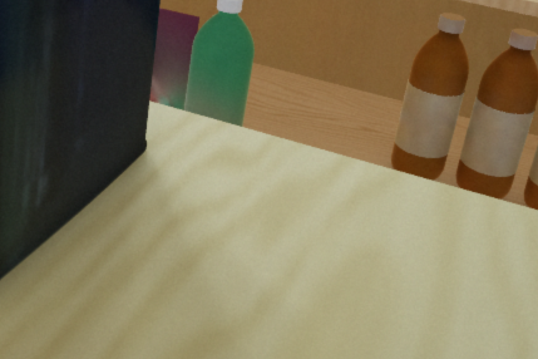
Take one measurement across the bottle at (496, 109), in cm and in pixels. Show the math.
Actual span: about 7.1 cm
Edge pixels: (474, 103), (531, 119)
Apparent span = sqrt((531 - 474)^2 + (119 - 103)^2) = 59 px
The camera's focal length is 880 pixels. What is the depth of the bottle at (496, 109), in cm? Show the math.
Depth = focal length * actual span / apparent span = 880 * 7.1 / 59 = 105.9 cm
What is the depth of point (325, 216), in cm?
29.5
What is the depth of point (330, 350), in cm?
23.4
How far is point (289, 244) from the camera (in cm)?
27.8
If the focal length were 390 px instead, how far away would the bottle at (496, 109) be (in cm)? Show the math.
Depth = focal length * actual span / apparent span = 390 * 7.1 / 59 = 46.9 cm
